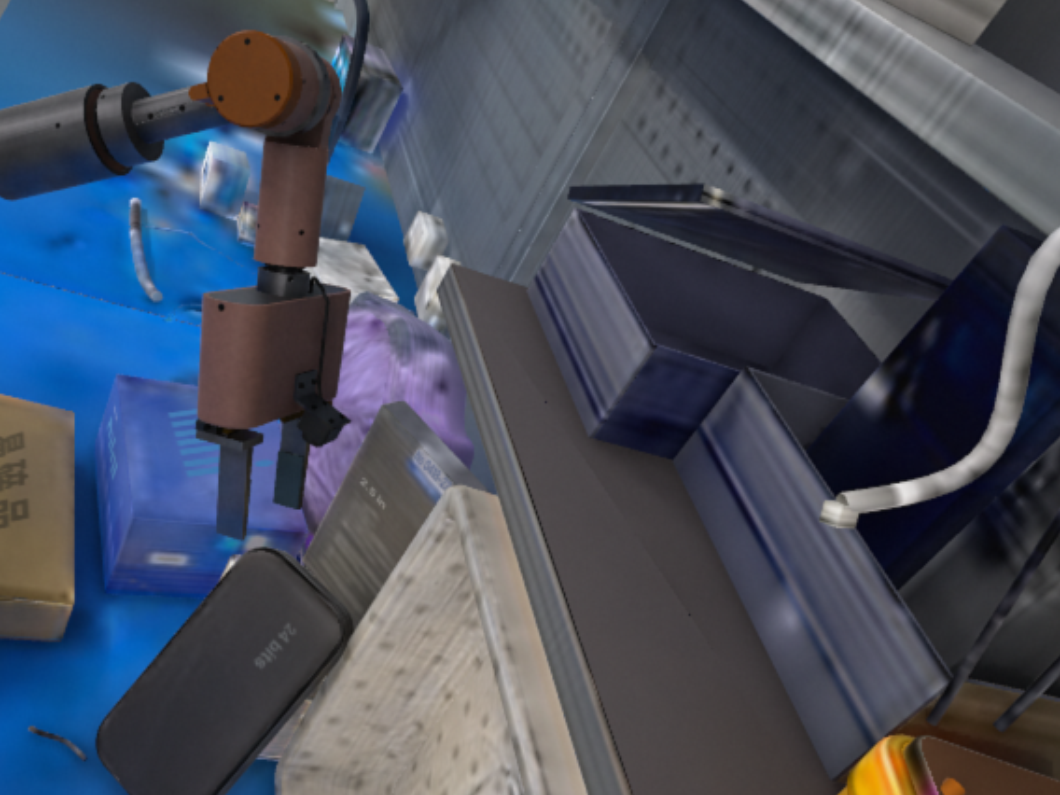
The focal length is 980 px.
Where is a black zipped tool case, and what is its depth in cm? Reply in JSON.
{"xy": [267, 642], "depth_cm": 73.2}
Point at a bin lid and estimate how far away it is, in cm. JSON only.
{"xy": [747, 232], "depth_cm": 51.3}
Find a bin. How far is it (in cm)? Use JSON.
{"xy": [674, 316], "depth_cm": 65.5}
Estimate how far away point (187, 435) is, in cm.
94.3
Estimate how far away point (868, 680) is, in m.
0.385
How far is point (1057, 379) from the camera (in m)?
0.407
